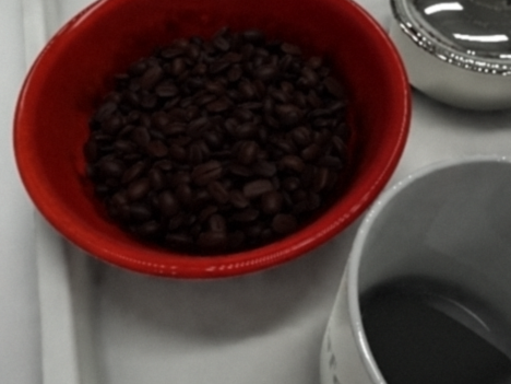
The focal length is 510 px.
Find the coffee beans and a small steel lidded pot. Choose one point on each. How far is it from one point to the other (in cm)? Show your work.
Coffee beans: at (173, 155), depth ≈ 21.9 cm
Small steel lidded pot: at (430, 76), depth ≈ 25.3 cm
Offset in the image plane ≈ 13.1 cm
Depth offset = 25.3 − 21.9 = 3.4 cm
Distance = √(offset in the image plane² + depth offset²) = √(13.1² + 3.4²) = 13.5 cm
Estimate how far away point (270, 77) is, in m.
0.24
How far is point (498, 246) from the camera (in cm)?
17.0
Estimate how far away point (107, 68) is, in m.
0.25
